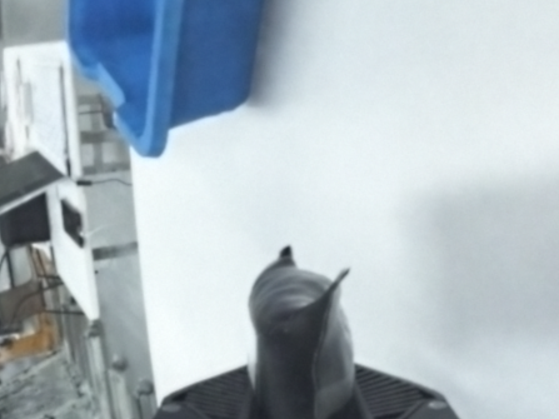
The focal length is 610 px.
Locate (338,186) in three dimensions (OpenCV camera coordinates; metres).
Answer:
(0.032, -0.012, 0.337)

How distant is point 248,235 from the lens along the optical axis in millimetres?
440

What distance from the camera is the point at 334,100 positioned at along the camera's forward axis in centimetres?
32.5

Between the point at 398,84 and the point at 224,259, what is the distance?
9.65 inches

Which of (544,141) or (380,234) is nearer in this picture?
(544,141)

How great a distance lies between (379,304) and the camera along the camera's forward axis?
32.3 centimetres

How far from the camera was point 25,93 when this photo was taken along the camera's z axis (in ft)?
4.970

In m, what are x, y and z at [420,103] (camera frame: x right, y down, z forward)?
(0.064, -0.047, 0.270)

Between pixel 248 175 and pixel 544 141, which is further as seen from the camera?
pixel 248 175

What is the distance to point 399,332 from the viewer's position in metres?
0.313

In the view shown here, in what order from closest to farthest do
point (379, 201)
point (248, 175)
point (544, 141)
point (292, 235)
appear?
1. point (544, 141)
2. point (379, 201)
3. point (292, 235)
4. point (248, 175)

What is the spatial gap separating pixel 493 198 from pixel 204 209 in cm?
29.5

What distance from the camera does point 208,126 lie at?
0.467 m

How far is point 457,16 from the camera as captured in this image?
0.790 feet

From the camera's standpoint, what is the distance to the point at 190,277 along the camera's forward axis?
55.3 centimetres

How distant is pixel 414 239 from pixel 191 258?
29.0 cm

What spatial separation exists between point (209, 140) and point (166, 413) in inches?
13.10
